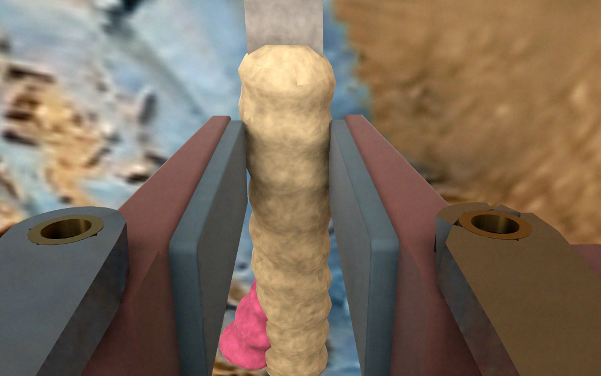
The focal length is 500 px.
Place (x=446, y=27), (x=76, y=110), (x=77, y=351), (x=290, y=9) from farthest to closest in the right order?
(x=76, y=110), (x=446, y=27), (x=290, y=9), (x=77, y=351)

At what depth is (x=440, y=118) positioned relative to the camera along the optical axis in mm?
141

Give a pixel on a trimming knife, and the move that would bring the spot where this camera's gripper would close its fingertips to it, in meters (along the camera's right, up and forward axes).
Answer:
(288,91), offset (0.000, 0.014, -0.013)

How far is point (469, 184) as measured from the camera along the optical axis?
0.154 meters

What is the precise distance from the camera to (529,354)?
27mm

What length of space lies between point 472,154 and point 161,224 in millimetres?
114

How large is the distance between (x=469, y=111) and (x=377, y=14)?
0.124 feet

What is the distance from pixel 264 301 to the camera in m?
0.131

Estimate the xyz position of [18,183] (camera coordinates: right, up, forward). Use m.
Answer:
(-0.089, 0.002, 0.158)

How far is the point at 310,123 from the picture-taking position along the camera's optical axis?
10.2 centimetres

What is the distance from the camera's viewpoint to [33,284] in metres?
0.034

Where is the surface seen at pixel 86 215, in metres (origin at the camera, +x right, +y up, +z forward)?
(-0.019, -0.002, 0.045)

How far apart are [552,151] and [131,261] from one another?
0.444 feet

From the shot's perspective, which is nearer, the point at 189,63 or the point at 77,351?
the point at 77,351

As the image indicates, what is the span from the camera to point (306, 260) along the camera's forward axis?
0.394ft

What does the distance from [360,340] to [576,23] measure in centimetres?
10.7

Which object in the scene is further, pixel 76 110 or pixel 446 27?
pixel 76 110

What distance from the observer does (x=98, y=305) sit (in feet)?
0.115
